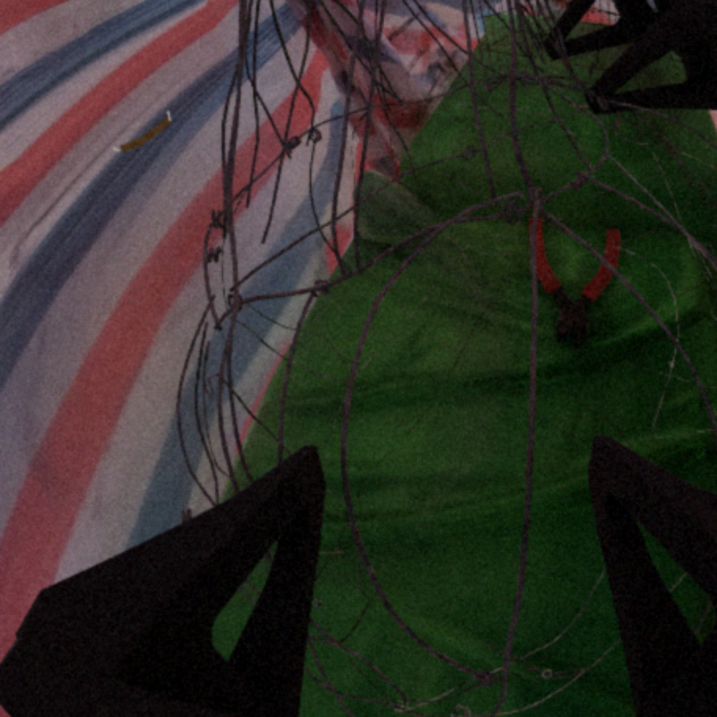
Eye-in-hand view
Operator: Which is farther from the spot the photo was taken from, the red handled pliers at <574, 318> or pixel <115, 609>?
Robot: the red handled pliers at <574, 318>
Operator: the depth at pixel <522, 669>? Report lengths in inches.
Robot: 11.1 inches
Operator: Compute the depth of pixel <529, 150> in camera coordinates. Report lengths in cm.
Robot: 51.2 centimeters
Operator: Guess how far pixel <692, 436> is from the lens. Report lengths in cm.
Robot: 33.0 centimeters
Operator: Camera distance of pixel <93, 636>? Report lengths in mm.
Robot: 44 millimeters
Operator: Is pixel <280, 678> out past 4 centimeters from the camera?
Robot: yep
